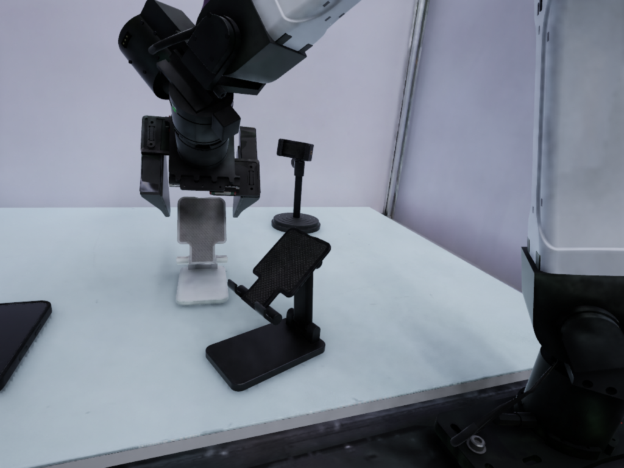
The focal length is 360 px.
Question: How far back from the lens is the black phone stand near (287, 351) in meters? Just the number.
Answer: 0.380

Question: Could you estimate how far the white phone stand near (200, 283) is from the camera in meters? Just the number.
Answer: 0.511

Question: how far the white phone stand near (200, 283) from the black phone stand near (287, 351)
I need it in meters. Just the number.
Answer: 0.194

